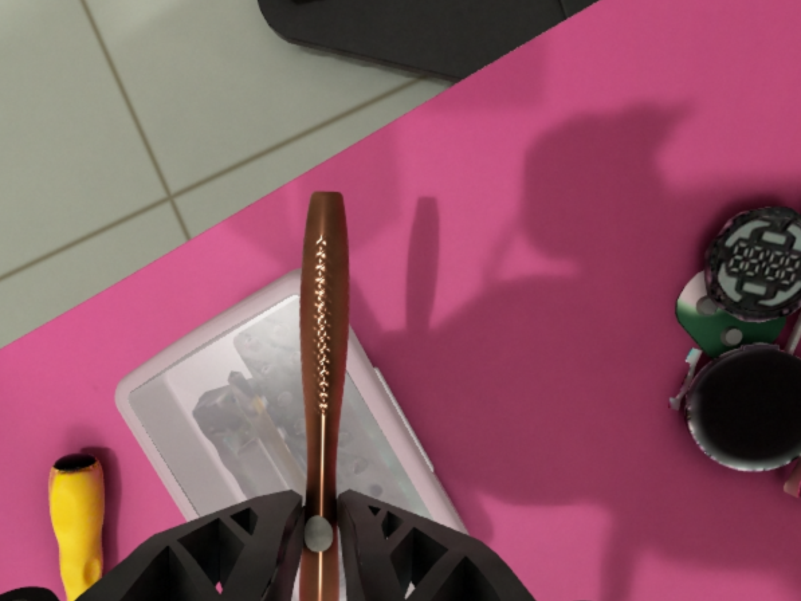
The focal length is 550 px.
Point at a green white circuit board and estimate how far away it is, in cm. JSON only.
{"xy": [725, 333], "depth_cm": 17.0}
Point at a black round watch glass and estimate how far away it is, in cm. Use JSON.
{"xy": [784, 416], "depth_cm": 16.9}
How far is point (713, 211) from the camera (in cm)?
16.7
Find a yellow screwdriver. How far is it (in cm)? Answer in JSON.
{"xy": [73, 535], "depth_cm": 19.1}
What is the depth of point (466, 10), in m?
0.530
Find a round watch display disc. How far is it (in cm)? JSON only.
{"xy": [760, 251], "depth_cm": 16.2}
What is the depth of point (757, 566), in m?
0.184
